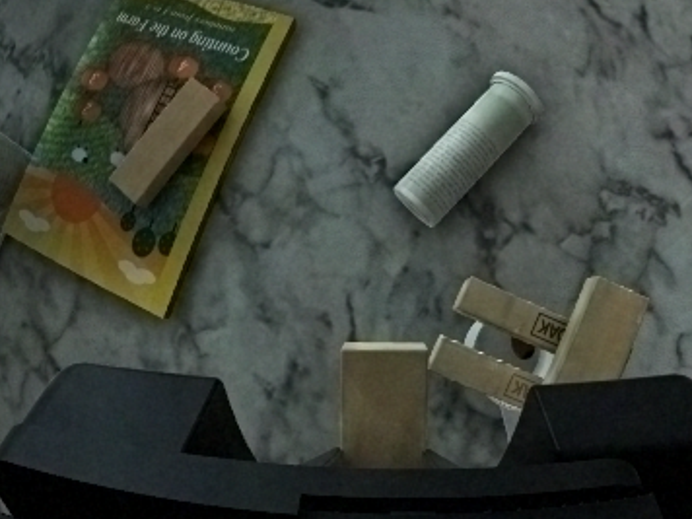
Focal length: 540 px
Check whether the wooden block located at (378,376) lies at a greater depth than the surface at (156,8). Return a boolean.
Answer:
false
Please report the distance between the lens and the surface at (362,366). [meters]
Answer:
about 0.151 m
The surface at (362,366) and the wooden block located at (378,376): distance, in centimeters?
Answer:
about 0.5 cm
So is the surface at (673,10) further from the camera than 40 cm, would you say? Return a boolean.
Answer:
false
